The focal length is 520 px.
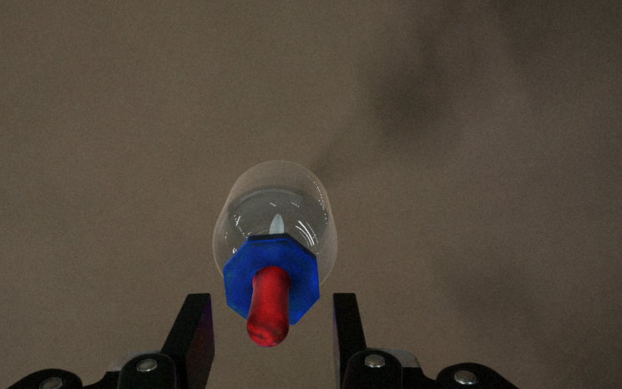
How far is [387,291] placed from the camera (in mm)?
303

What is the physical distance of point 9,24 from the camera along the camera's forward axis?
258mm

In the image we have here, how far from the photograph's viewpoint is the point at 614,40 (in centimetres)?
27.0

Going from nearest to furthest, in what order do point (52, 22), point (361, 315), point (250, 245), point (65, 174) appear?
point (250, 245), point (52, 22), point (65, 174), point (361, 315)

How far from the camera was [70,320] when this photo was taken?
301 mm

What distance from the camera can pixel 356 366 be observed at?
4.47 inches

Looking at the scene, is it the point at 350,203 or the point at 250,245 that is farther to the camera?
the point at 350,203

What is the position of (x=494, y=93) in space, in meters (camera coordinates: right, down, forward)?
(0.096, -0.053, 0.275)

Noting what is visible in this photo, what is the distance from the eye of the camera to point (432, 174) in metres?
0.29

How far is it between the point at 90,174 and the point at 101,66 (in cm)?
5.7

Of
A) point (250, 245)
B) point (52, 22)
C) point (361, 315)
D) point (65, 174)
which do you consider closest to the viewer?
point (250, 245)

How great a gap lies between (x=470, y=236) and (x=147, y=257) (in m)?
0.18

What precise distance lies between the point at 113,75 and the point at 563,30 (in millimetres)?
231

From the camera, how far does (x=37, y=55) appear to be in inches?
10.34

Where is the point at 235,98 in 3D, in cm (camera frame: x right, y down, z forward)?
(-3.9, -5.0, 27.2)

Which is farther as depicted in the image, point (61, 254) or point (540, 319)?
point (540, 319)

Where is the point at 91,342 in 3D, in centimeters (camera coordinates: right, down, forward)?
(-12.8, 8.6, 30.5)

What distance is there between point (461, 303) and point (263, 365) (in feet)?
0.40

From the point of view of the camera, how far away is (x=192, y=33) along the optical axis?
26.2 cm

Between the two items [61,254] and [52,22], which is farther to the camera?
[61,254]

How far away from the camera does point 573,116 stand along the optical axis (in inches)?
11.02

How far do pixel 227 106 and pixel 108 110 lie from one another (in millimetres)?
62
